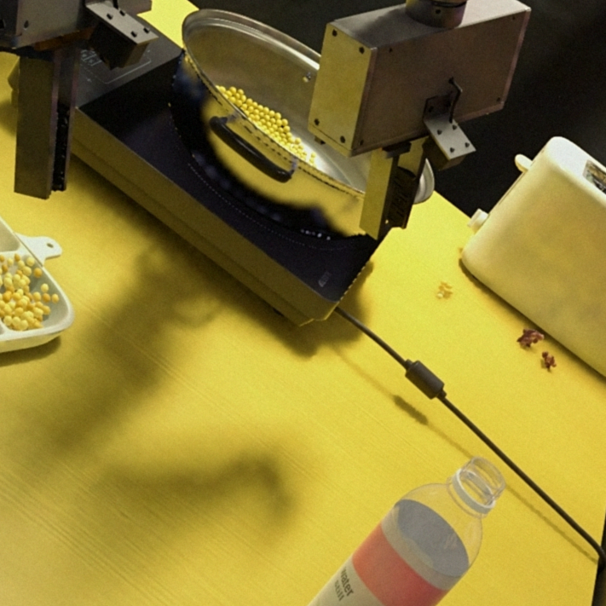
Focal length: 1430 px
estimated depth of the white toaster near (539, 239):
159.2 centimeters
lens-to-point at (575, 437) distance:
146.8 centimeters
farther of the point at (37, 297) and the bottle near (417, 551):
the point at (37, 297)
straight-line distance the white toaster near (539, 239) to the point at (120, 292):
59.8 centimeters
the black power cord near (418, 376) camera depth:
128.6 centimeters
